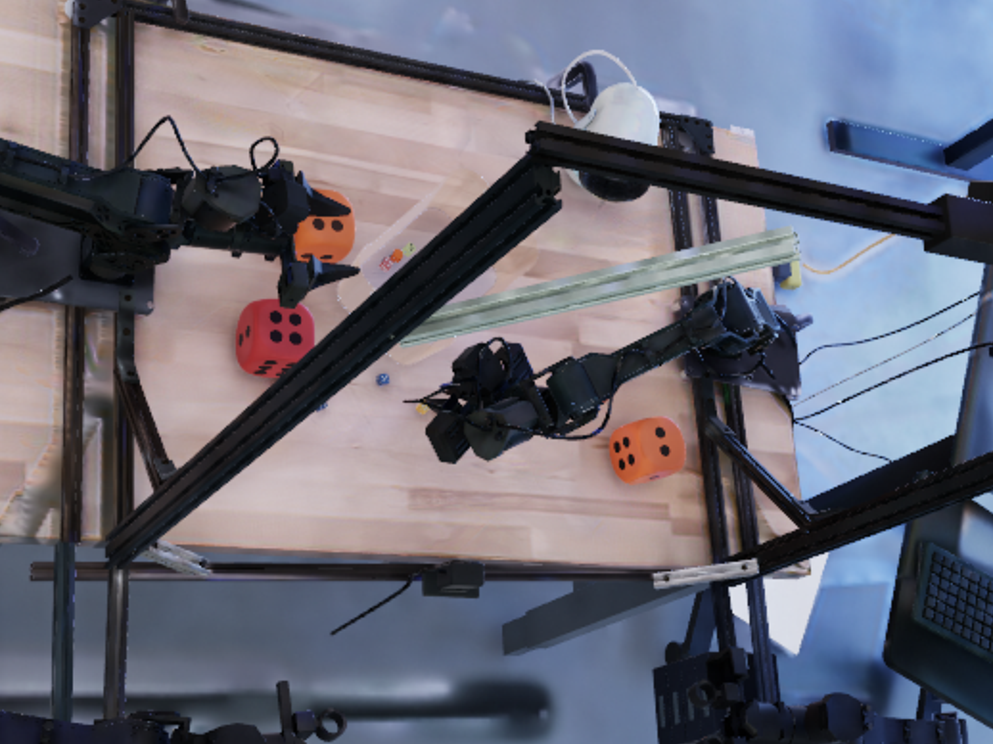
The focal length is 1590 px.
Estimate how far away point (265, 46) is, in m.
2.19
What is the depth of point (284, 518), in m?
2.00
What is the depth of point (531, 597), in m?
3.13
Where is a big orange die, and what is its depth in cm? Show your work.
Location: (646, 447)
Edge pixels: (611, 462), (684, 437)
Apparent size = sqrt((684 - 611)**2 + (462 - 437)**2) = 77 px
Physical size ~ 11.0 cm
Distance from the camera = focal length * physical size / apparent size = 1590 * 11.0 / 77 = 227.1 cm
